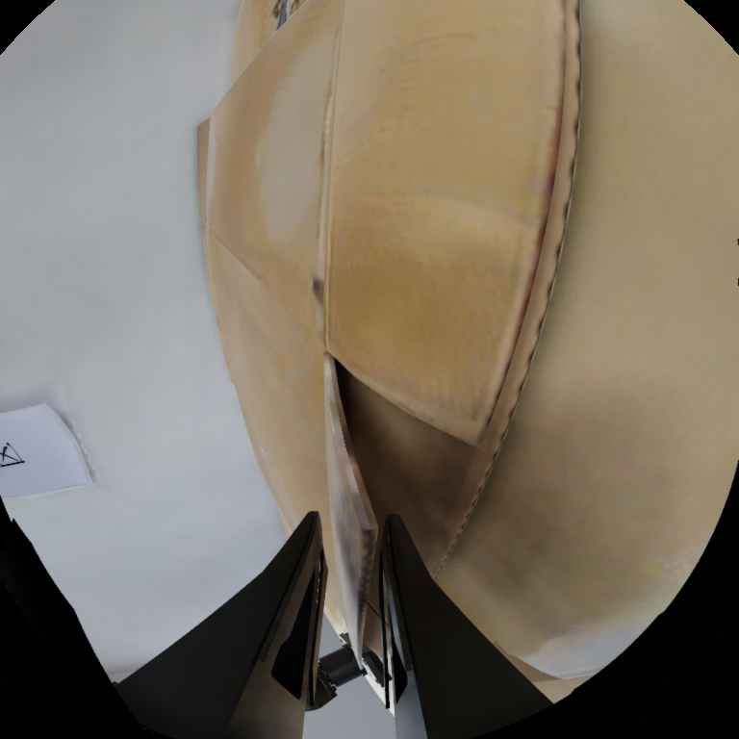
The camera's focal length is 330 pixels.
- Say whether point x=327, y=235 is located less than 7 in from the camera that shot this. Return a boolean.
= true
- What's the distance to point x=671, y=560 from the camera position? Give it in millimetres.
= 40
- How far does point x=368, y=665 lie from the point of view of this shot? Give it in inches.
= 13.6
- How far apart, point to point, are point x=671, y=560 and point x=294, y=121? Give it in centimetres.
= 15.6
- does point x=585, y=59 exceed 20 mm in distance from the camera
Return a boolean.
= true
